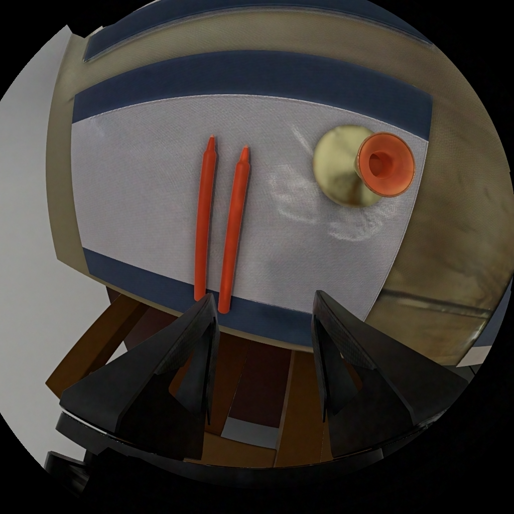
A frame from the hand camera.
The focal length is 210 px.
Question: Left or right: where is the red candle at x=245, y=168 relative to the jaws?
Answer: left

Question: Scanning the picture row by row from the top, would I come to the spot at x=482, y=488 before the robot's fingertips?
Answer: no

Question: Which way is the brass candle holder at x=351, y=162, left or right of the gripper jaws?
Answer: right

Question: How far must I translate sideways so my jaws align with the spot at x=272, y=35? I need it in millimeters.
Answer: right 11 millimeters

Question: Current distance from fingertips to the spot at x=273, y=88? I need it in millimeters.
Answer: 166 millimeters

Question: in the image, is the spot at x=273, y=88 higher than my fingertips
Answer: yes

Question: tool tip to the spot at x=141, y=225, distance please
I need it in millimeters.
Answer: 184 millimeters

